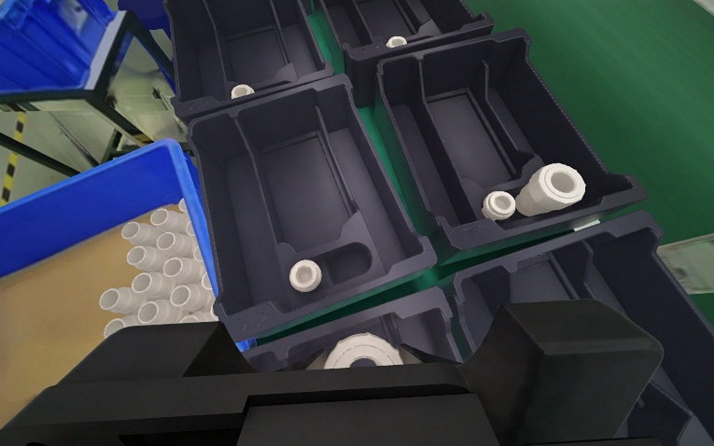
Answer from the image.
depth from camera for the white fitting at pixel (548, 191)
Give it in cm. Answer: 24.4 cm
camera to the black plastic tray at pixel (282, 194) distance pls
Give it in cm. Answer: 34.3 cm
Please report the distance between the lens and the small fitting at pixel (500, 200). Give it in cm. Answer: 27.5 cm
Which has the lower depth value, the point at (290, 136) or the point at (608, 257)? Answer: The point at (608, 257)
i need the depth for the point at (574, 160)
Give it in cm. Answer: 29.5 cm
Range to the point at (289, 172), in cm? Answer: 35.4 cm
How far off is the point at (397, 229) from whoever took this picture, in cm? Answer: 30.2 cm
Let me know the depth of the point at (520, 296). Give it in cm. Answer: 28.5 cm
